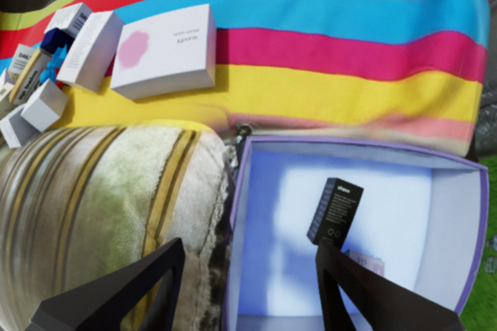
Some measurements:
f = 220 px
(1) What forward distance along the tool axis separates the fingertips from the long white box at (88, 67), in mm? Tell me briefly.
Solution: 101 millimeters forward.
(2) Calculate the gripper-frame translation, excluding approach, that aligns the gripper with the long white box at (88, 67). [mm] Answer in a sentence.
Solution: The move is 163 millimeters to the left and 113 millimeters up.
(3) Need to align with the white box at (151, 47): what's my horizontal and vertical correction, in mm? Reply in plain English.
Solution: 83 millimeters to the left and 114 millimeters up in the gripper's own frame.
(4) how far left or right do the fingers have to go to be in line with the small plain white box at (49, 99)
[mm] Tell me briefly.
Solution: Something like 219 millimeters to the left.
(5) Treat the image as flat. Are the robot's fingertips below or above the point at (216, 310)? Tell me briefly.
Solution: The robot's fingertips appear above the point at (216, 310) in the image.
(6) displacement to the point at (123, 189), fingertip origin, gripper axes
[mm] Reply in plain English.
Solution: 85 millimeters to the left, 17 millimeters up and 30 millimeters forward in the hand's frame.
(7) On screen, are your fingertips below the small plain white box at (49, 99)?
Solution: Yes.
